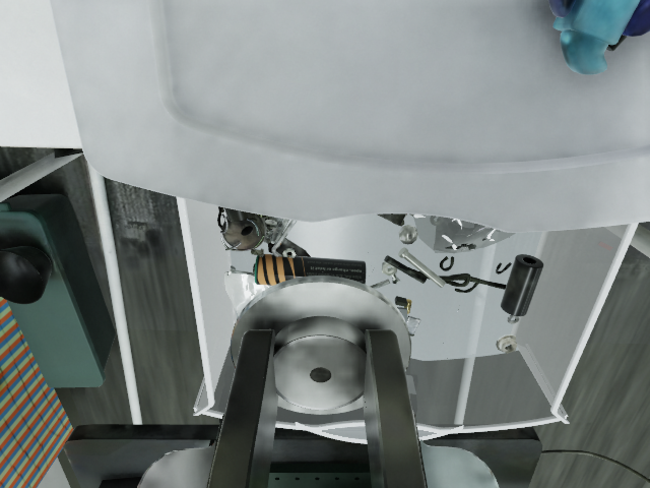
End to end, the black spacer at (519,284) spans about 0.029 metres.
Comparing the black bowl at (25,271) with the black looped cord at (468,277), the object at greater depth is the black bowl.
